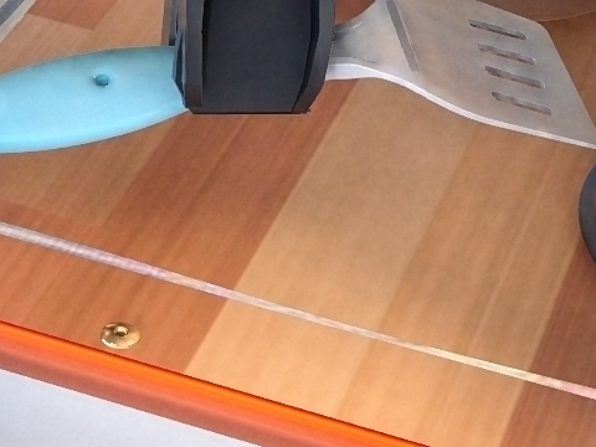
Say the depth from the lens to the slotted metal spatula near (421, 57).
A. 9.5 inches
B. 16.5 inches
B.

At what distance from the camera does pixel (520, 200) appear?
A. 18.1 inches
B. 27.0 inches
A.

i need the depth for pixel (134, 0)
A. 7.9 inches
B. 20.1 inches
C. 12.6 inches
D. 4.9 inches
B.

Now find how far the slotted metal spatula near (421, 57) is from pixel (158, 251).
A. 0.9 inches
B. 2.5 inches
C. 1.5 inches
B.

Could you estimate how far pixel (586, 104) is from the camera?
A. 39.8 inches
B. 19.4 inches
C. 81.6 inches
B.

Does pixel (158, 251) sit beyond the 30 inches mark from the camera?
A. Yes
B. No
B.

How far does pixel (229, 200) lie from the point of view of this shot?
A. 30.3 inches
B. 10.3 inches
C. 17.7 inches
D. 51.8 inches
C.

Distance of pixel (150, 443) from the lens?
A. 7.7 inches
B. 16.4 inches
B.

